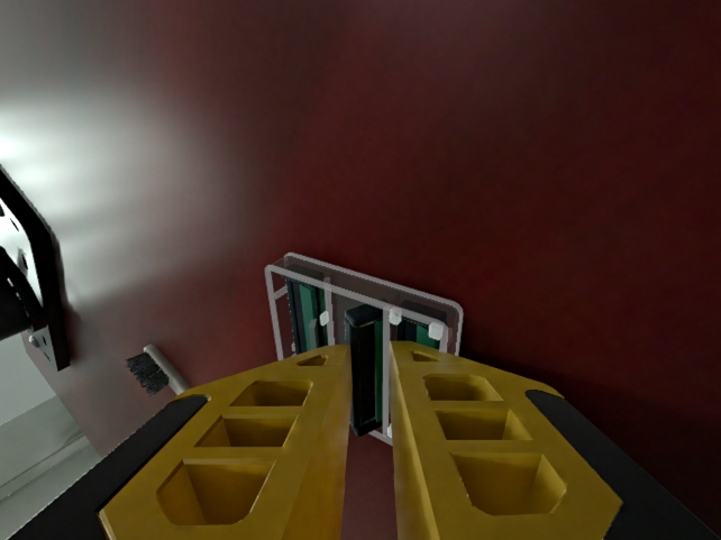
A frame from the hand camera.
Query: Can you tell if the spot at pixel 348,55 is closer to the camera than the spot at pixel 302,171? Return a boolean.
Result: True
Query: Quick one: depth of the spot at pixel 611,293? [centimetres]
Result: 6.6
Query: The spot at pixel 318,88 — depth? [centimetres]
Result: 8.7
